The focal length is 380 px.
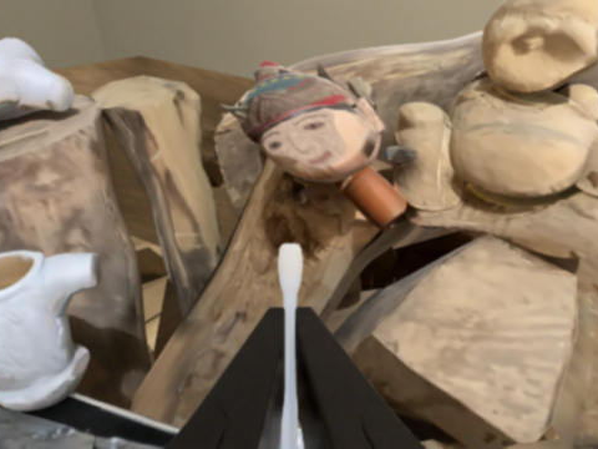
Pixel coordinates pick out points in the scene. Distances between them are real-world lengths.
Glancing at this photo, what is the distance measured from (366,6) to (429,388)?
58.76 inches

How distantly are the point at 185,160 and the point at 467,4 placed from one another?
3.890 feet

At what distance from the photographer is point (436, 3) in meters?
1.272

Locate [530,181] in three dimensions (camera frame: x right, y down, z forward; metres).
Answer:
(0.139, -0.026, 0.237)

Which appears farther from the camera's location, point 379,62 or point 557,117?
point 379,62

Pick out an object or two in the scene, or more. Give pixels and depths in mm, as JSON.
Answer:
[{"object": "upright log", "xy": [163, 157], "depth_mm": 423}]

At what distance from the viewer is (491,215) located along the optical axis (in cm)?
27.1

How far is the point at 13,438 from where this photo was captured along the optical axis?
0.839 feet

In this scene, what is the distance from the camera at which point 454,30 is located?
1.271m

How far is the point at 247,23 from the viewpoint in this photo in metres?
1.810

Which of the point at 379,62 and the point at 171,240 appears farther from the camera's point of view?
the point at 171,240

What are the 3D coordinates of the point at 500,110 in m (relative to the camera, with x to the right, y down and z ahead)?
(0.126, -0.072, 0.247)

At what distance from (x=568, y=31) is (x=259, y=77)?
0.630ft

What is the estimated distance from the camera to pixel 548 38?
0.726 ft

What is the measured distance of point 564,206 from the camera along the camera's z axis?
0.259 meters

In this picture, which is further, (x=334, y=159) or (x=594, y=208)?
(x=594, y=208)

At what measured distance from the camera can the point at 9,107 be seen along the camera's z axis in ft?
1.084

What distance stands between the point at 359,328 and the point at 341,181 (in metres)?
0.138
